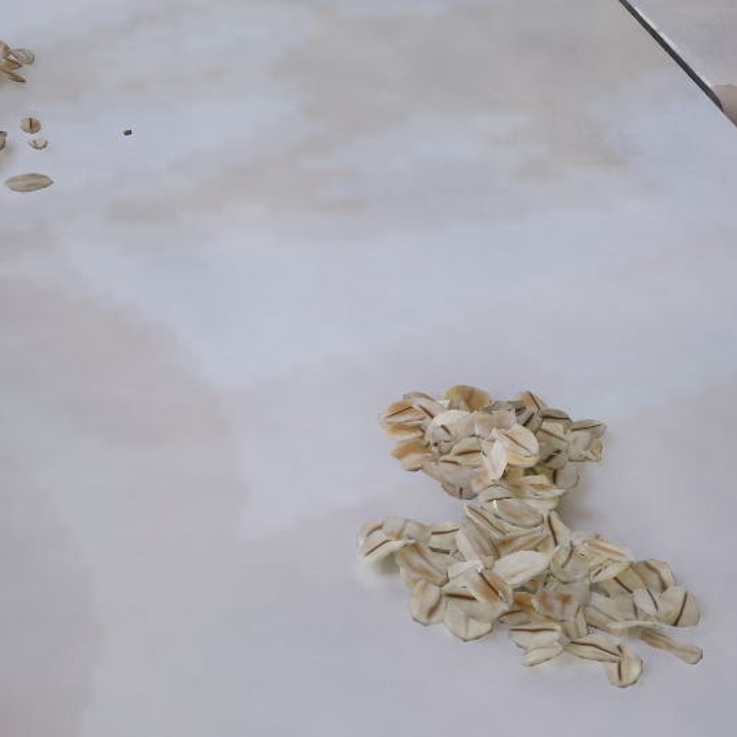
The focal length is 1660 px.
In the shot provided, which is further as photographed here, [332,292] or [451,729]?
[332,292]

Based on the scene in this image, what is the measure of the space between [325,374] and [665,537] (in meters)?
0.07

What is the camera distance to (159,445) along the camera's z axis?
0.27 meters

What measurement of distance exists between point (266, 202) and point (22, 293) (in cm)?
6.2

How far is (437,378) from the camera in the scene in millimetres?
292

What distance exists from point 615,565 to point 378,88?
0.575 ft

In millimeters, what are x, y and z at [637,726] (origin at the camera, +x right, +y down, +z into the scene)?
(37, 50, 230)

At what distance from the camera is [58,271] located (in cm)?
30.3

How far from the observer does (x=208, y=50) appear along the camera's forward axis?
0.40m

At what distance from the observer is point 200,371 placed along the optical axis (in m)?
0.28

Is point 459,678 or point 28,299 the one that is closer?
point 459,678

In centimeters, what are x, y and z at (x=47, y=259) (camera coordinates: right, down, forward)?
(-5.9, -2.0, 30.6)

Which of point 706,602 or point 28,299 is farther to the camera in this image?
point 28,299

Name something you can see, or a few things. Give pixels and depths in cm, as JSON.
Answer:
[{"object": "spilt oats", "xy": [504, 452], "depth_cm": 26.5}]

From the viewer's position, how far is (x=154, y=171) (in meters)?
0.34

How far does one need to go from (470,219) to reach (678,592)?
11.7 centimetres

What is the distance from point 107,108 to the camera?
1.188ft

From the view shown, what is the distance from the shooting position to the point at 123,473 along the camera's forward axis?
258 mm
